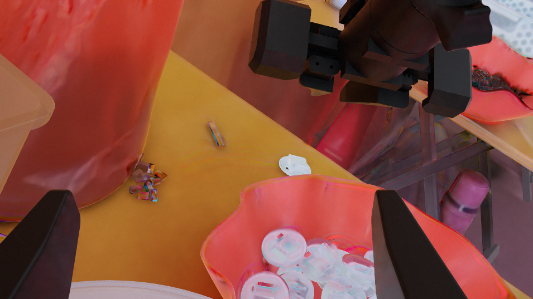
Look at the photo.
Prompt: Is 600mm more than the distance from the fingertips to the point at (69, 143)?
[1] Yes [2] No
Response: 1

